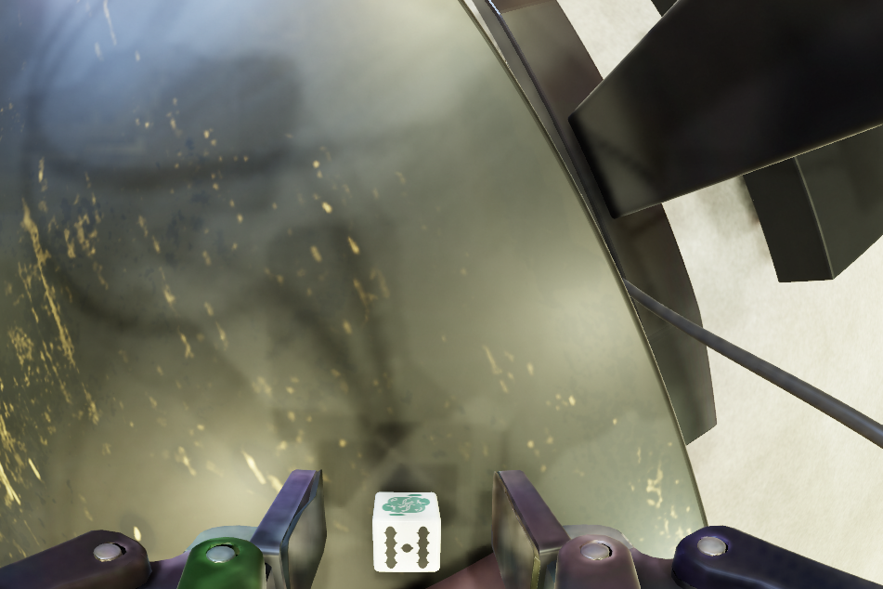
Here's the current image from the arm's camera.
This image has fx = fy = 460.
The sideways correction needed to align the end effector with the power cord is sixteen centimetres right.
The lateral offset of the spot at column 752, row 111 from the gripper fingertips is seventeen centimetres right.
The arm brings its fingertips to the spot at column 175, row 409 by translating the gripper six centimetres left, two centimetres up and one centimetre forward.
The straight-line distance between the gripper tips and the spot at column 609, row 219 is thirty-four centimetres.
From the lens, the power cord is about eleven centimetres away.
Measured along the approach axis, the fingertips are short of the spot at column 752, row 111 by seven centimetres.
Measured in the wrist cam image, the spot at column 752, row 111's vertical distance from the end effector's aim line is fourteen centimetres up.
